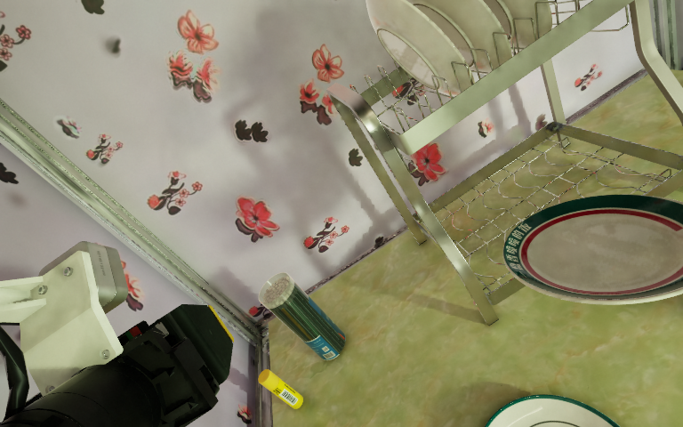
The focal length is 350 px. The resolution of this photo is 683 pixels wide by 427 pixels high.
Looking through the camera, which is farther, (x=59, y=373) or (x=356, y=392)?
(x=356, y=392)

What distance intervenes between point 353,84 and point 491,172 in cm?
35.5

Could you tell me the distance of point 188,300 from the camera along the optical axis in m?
0.801

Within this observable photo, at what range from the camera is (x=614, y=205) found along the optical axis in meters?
0.401

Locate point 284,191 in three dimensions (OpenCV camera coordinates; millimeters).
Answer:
(-130, -49, 802)

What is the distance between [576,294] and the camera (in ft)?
1.049

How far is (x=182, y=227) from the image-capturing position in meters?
0.788

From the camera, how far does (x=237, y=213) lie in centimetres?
80.1

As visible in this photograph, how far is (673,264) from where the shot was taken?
1.018ft

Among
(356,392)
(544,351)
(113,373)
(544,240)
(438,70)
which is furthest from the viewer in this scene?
(356,392)

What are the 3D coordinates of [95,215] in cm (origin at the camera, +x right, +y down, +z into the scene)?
(-47.5, 0.4, 68.4)

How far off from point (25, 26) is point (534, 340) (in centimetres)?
94.6

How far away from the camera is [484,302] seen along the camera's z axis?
552 mm

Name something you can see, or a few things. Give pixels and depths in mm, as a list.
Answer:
- silver dish rack (597, 12): 408 mm
- white plate (620, 268): 331 mm
- clear container (308, 330): 653 mm
- yellow cylinder (293, 396): 649 mm

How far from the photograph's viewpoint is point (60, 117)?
0.647 meters

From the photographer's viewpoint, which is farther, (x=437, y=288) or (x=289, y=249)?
(x=289, y=249)

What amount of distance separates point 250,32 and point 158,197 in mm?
381

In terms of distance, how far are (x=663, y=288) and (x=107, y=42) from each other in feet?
2.704
